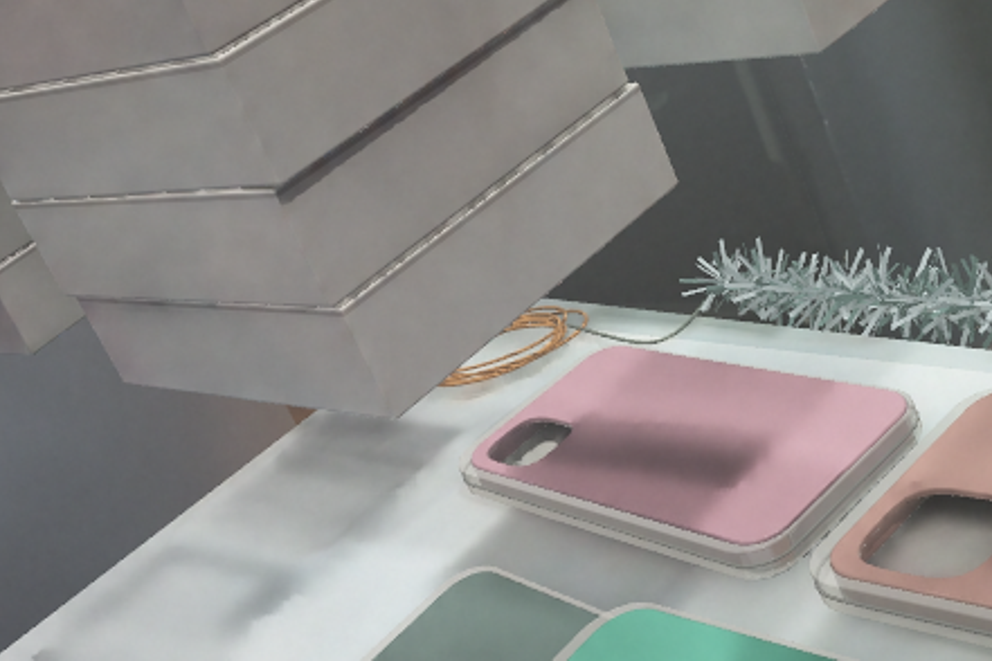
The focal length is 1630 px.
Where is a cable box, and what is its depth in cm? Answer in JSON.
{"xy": [356, 363], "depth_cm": 22.7}
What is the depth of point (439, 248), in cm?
23.4
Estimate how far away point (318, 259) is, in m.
0.220
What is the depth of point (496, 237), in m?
0.241
